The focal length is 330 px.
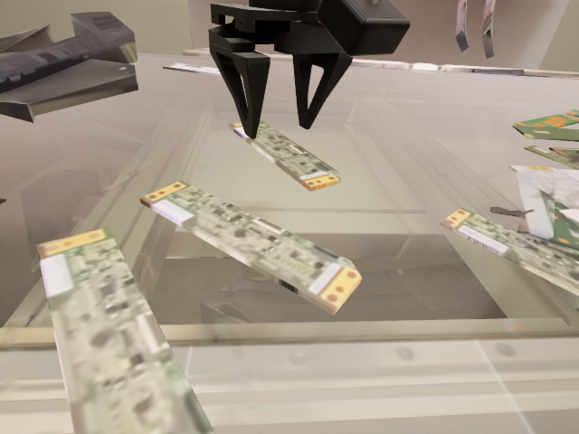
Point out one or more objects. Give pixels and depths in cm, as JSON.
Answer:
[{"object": "dark grey housing", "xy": [42, 76], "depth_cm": 43.2}, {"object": "green board", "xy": [270, 144], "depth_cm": 33.1}]

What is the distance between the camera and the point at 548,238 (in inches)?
9.05

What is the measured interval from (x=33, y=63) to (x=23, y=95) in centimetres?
7.3

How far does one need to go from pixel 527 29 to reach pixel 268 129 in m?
1.26

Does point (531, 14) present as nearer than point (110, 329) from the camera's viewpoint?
No

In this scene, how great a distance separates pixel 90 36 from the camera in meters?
0.52

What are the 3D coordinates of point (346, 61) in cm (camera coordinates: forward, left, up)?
(28.4, -4.8, 13.3)

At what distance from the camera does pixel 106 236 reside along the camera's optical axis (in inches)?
7.79

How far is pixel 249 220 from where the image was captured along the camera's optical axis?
221 millimetres

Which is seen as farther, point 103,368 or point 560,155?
point 560,155

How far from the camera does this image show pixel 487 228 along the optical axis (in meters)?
0.24

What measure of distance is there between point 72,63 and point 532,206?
587mm

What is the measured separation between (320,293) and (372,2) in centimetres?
17.0

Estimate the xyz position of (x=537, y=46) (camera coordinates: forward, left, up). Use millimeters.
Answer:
(1171, -876, 601)

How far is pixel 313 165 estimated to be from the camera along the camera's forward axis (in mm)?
297

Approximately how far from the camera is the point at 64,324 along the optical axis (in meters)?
0.15

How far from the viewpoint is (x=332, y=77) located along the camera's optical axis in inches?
11.42

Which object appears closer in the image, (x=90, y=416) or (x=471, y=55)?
(x=90, y=416)
